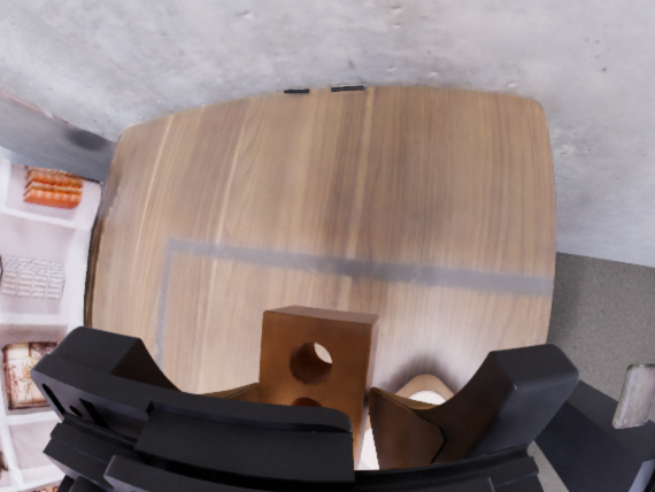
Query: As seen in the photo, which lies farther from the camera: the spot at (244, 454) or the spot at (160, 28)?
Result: spot at (160, 28)
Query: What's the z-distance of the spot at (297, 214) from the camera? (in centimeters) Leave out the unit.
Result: 33.3
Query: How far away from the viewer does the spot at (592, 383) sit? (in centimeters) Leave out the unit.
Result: 79.8
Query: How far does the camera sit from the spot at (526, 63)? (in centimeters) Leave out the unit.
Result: 21.8
